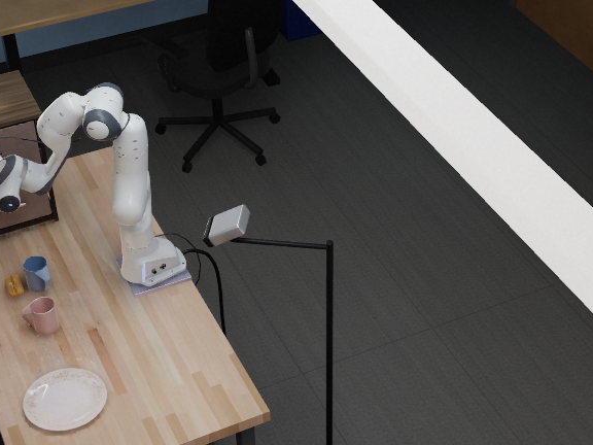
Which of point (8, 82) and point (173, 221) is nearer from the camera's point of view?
point (8, 82)

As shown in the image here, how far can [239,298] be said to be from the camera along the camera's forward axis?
16.710 ft

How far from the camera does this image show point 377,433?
450.5cm

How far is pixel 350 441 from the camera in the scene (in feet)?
14.687

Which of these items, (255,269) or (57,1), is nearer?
(255,269)

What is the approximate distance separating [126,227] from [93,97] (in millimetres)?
484

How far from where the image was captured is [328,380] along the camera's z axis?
148.19 inches

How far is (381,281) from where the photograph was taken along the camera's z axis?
515.7cm

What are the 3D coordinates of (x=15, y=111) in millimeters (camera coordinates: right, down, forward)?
(-956, -377, 4004)

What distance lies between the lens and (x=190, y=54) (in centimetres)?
572.3

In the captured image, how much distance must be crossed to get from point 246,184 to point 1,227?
5.637 ft

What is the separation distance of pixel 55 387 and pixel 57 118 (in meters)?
0.835

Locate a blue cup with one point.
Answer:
(40, 268)

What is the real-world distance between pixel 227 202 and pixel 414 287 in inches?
41.12

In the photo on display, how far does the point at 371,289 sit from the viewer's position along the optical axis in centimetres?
511.8

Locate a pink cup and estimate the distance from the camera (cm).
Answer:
[49,321], 381.4 cm

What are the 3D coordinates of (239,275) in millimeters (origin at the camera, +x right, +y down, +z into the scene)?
(-253, 235, 5204)

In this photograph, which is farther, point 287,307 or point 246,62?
point 246,62

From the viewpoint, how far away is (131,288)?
13.081 feet

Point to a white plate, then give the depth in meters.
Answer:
(50, 403), 3.616 meters
